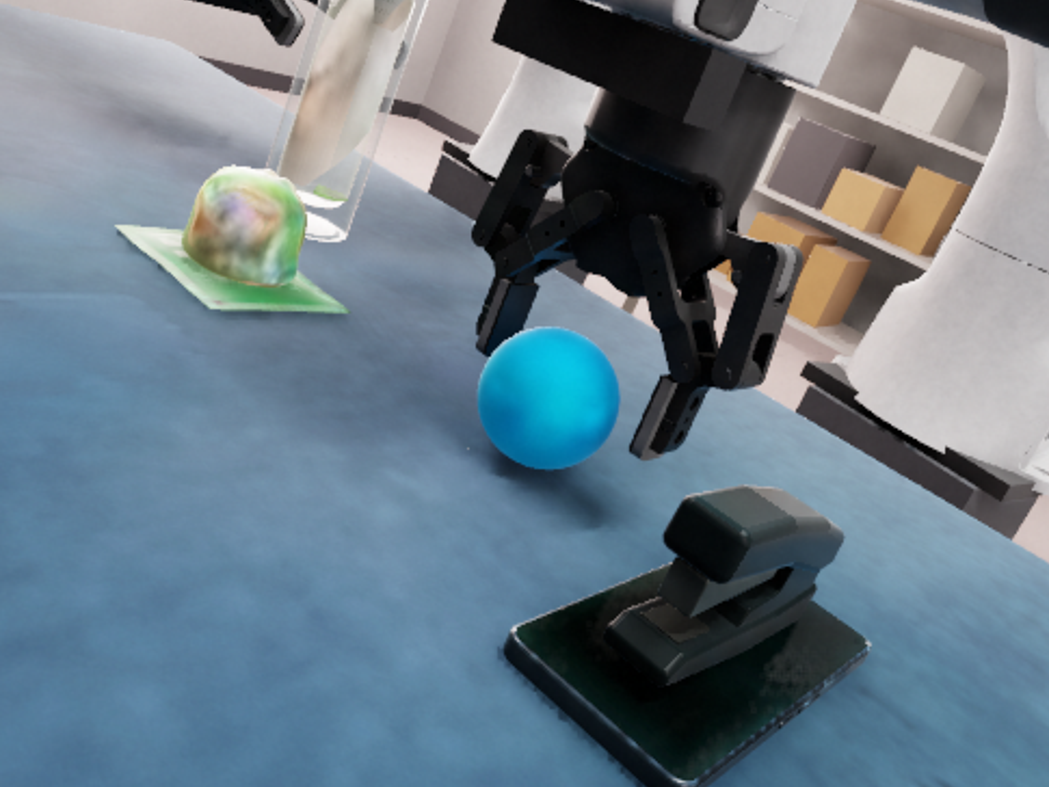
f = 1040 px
So which is further, the blue ball or the black stapler? Tell me briefly.
The blue ball, I'd say.
Does the blue ball measure less than 100 mm from side to side? Yes or no?
yes
